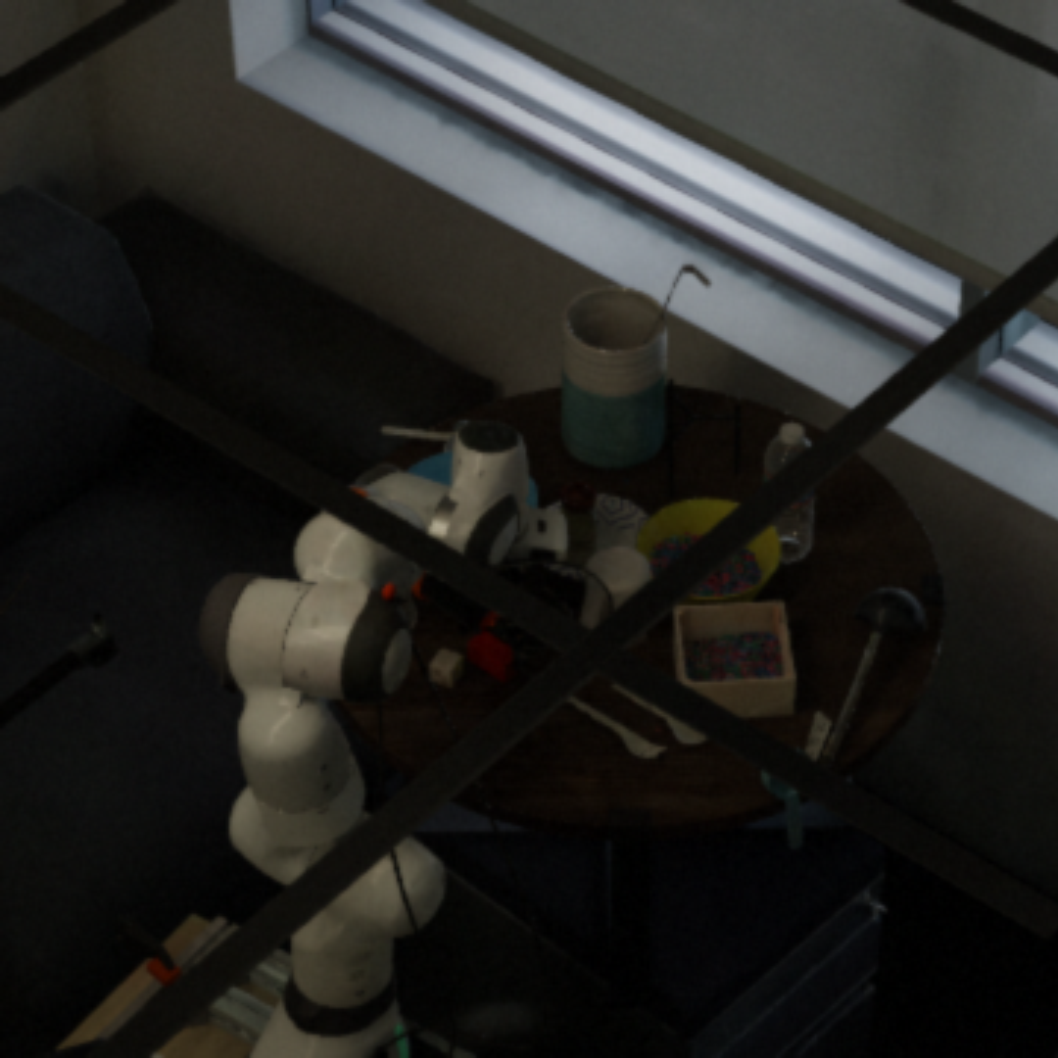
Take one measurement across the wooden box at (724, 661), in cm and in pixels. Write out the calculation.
True size ≈ 14.2 cm
Opposite edges: (676, 664), (792, 657)
Size in pixels = √((792 − 676)² + (664 − 657)²) = 116 px
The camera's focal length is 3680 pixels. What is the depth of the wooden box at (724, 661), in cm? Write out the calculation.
Distance from the camera = focal length × true size / size in pixels = 3680 × 14.2 / 116 = 450.5 cm
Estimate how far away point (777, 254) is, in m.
5.25
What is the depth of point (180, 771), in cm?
510.8
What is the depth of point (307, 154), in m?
5.50
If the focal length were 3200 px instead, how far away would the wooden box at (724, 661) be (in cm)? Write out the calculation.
Distance from the camera = focal length × true size / size in pixels = 3200 × 14.2 / 116 = 391.7 cm
